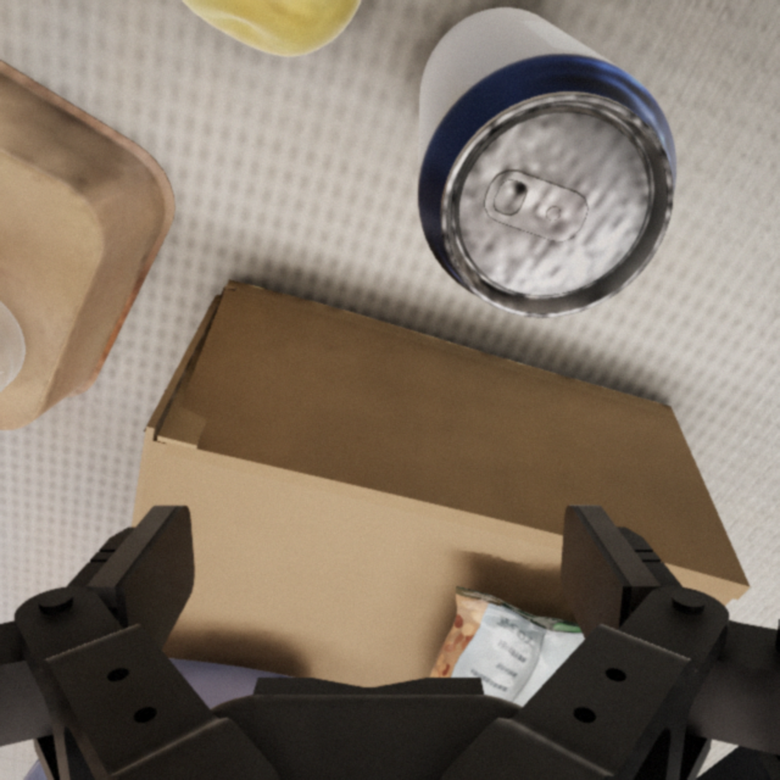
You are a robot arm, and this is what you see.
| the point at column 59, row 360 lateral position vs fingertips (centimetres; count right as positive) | -16 |
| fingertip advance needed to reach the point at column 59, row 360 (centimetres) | 17 |
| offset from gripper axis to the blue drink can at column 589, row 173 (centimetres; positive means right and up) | [5, 8] |
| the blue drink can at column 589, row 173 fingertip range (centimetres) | 10 |
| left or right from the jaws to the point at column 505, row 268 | right |
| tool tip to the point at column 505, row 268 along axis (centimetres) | 3 |
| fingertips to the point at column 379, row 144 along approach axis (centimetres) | 17 |
